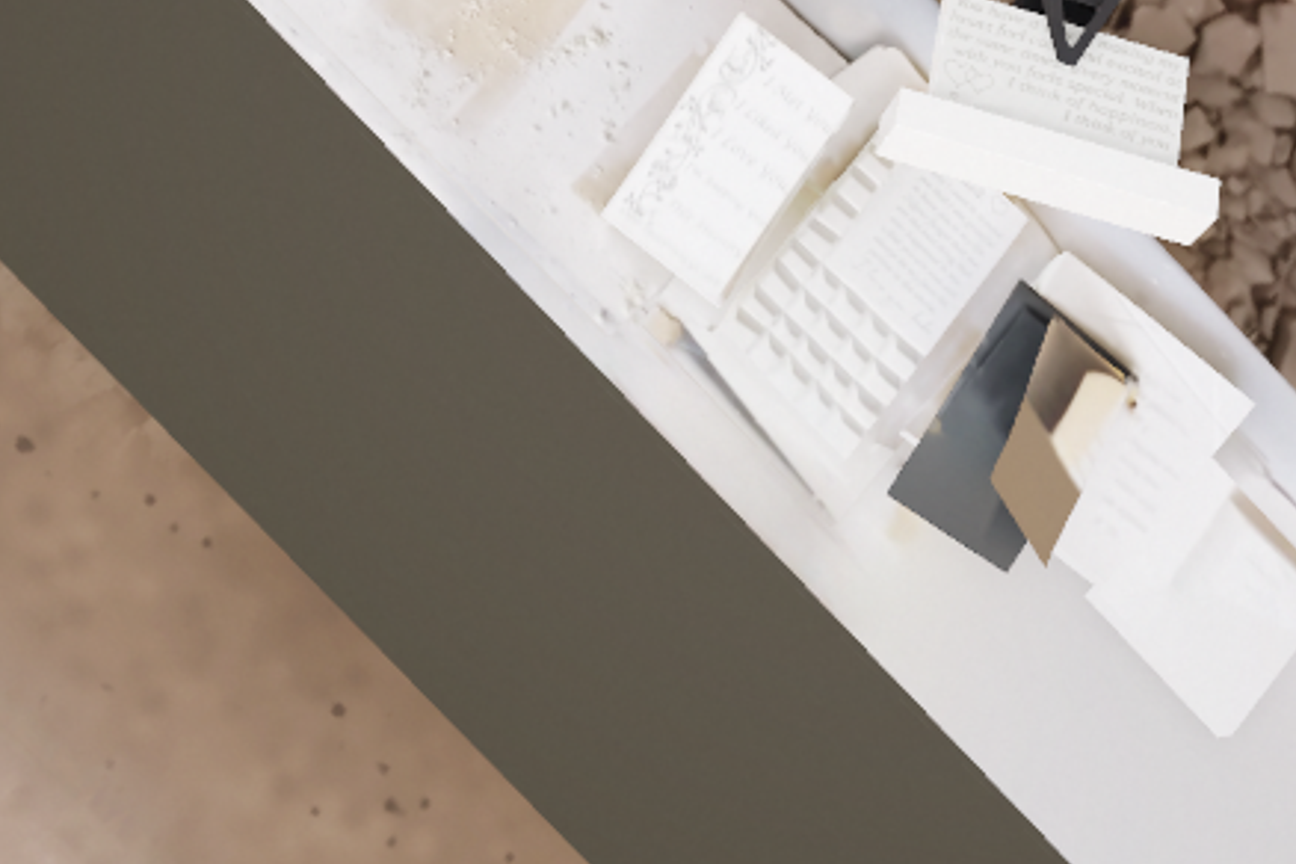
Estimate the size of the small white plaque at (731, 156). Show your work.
Real size ≈ 19.5 cm
Edge pixels: (659, 262), (801, 56)
Size in the image = √((801 - 659)² + (262 - 56)²) = 250 px
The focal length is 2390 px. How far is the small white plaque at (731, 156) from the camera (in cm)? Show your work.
Depth = focal length × real size / size in the image = 2390 × 19.5 / 250 = 186.4 cm
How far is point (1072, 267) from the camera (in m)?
2.002
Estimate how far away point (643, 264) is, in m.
1.910
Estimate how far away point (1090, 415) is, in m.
1.958
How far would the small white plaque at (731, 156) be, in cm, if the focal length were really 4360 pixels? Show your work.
Depth = focal length × real size / size in the image = 4360 × 19.5 / 250 = 340.1 cm
